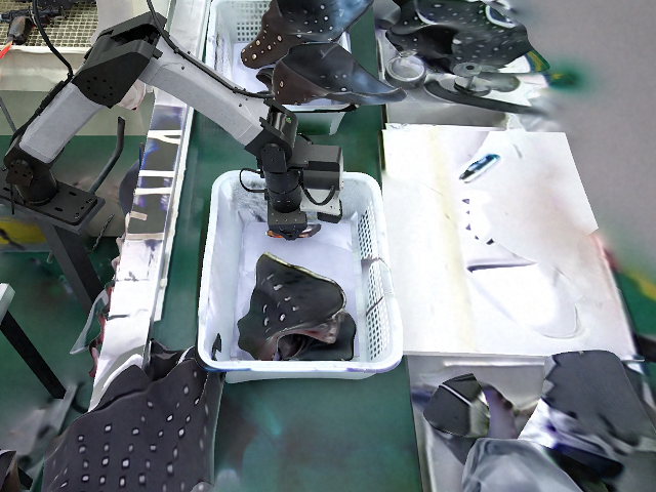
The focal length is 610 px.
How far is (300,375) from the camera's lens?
3.250ft

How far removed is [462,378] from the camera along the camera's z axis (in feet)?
3.25

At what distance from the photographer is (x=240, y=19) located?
1.47m

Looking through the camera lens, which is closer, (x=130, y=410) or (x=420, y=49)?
(x=130, y=410)

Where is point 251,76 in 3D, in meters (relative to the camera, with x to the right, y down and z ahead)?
(-0.177, -0.393, 1.420)

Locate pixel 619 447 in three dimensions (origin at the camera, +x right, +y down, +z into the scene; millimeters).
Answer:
(446, 308, 938)

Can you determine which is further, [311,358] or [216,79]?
[311,358]

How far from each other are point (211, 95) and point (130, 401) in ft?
1.53

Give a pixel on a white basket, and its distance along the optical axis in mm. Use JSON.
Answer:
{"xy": [371, 238], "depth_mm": 1095}

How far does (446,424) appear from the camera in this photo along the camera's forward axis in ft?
3.09

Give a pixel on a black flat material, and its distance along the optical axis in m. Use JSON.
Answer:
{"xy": [467, 401], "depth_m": 0.969}

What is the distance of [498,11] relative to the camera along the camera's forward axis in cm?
158.9

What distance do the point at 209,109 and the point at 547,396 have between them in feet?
2.26

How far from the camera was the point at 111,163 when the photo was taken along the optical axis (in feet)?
4.76

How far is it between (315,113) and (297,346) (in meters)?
0.50

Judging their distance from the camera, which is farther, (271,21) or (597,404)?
(271,21)

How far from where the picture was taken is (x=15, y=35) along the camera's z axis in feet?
4.29

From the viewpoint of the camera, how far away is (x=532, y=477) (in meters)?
0.85

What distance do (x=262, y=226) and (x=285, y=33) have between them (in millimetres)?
485
